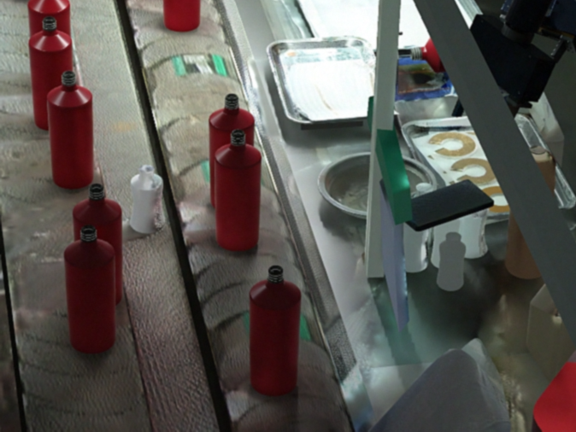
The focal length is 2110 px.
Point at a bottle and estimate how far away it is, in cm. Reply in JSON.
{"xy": [244, 163], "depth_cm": 344.8}
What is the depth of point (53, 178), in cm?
369.3
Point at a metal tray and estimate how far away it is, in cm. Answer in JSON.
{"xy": [320, 53], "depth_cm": 407.0}
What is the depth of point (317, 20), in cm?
420.6
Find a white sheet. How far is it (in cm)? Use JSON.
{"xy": [324, 86], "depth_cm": 395.7}
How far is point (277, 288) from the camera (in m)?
3.13
